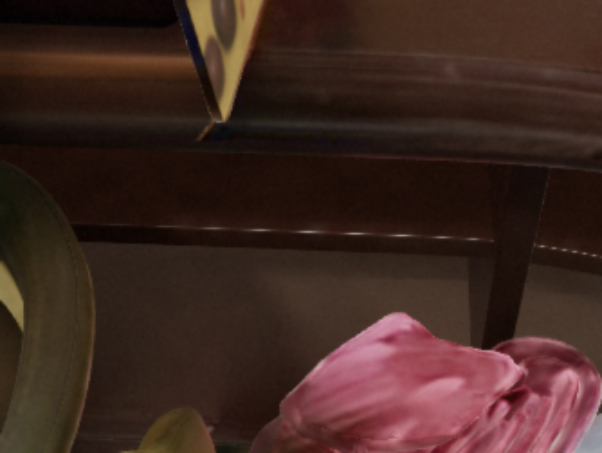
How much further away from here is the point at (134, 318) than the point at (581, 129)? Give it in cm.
Depth-wise, the point at (134, 318) exceeds the point at (581, 129) by 34.5 centimetres.

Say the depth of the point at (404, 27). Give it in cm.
The distance between the lens and the point at (404, 27) is 32.6 centimetres.

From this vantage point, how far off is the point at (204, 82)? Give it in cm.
From the lens, the point at (204, 82) is about 27.0 centimetres away.

